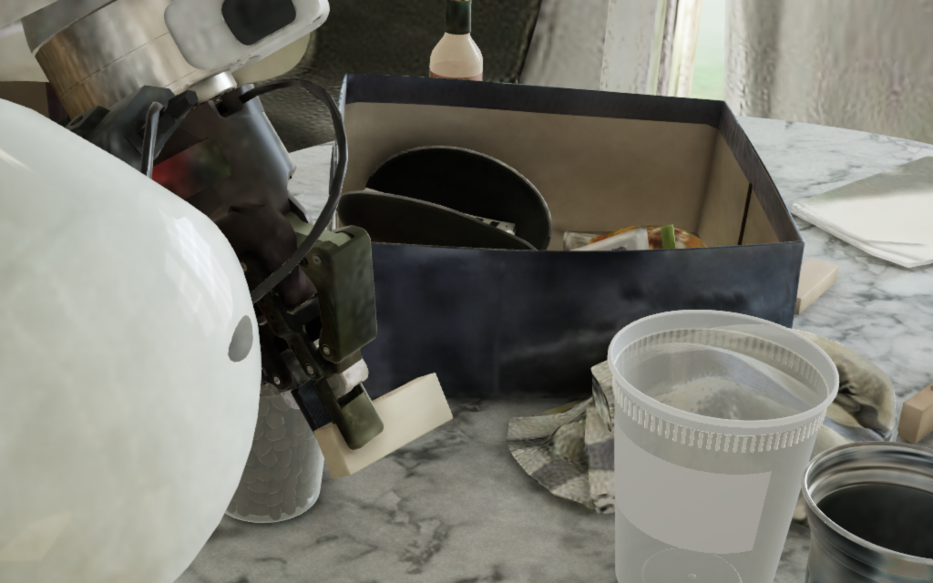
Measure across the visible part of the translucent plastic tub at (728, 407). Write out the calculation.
True size ~ 10.0 cm
Edges: (614, 446), (813, 446)
Apparent size = 813 - 614 = 199 px
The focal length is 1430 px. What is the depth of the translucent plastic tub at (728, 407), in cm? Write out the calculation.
Depth = focal length * true size / apparent size = 1430 * 10.0 / 199 = 71.9 cm
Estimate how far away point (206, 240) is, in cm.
27.1
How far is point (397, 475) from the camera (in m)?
0.872
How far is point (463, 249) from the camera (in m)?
0.884
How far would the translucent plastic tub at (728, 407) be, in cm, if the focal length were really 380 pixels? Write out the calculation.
Depth = focal length * true size / apparent size = 380 * 10.0 / 199 = 19.1 cm
